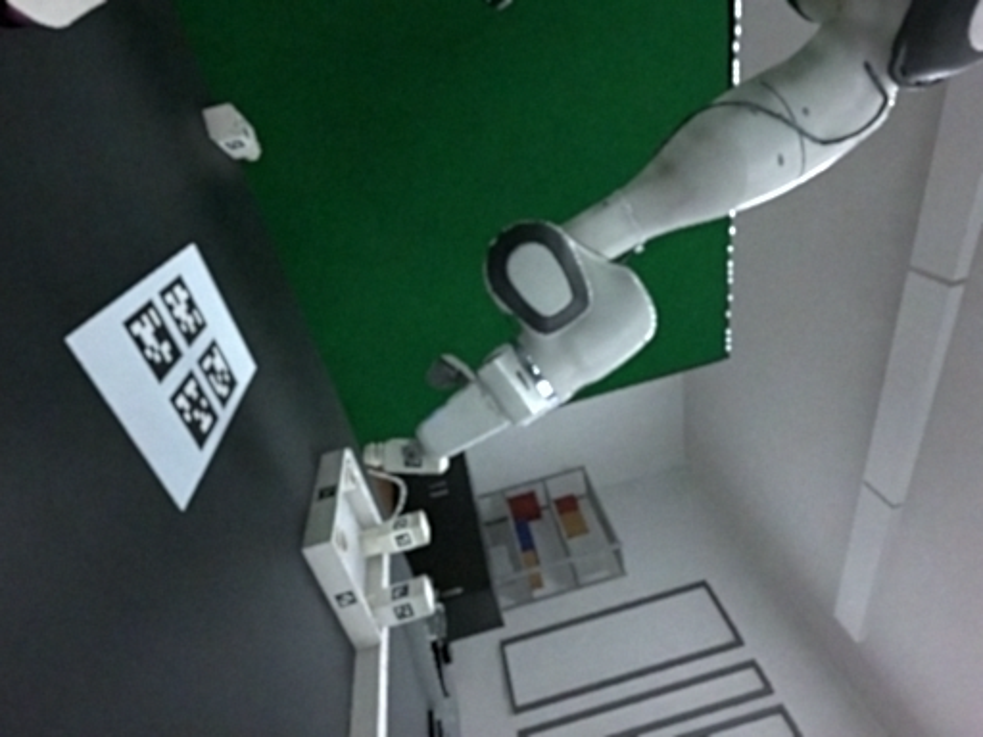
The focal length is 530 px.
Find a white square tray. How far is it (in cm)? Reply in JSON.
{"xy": [331, 553], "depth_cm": 53.7}
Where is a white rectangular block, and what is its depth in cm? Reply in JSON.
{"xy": [404, 603], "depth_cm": 60.0}
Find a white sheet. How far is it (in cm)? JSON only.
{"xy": [171, 356], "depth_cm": 39.3}
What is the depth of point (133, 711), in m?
0.269
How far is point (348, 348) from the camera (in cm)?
108.3
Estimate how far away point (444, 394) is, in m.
1.160
